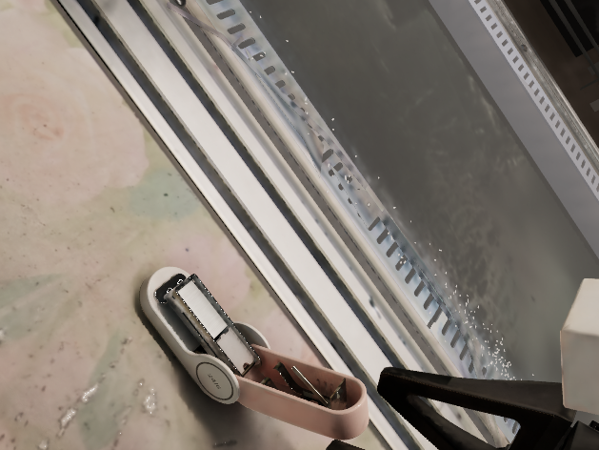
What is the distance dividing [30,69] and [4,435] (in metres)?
0.160

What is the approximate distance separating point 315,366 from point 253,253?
86 millimetres

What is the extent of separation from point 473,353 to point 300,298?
5.81 inches

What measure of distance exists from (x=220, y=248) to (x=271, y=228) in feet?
0.130

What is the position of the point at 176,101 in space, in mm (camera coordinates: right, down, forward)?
(-67, -67, 330)

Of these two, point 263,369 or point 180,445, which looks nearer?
point 180,445

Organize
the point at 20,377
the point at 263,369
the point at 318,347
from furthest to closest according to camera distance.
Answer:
the point at 318,347, the point at 263,369, the point at 20,377

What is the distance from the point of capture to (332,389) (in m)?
0.260

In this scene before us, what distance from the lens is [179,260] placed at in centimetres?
29.4

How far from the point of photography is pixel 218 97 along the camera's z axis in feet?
1.156

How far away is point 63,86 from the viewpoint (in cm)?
28.8

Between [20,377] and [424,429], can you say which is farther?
[424,429]

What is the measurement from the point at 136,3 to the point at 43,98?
0.099 m

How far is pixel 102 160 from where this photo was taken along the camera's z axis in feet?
0.940

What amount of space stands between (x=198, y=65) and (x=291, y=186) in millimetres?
88

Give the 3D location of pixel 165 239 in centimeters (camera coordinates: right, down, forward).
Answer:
(-6.5, 0.7, 29.3)

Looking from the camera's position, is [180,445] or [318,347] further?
[318,347]

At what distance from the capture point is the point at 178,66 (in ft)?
1.151

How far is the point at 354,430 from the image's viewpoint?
0.242m

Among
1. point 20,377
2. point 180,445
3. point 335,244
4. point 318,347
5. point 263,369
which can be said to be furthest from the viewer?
point 335,244

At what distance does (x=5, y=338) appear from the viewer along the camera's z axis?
0.231 meters

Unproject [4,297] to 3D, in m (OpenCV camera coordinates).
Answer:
(-0.114, 0.028, 0.236)

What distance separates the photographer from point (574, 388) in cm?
16.8
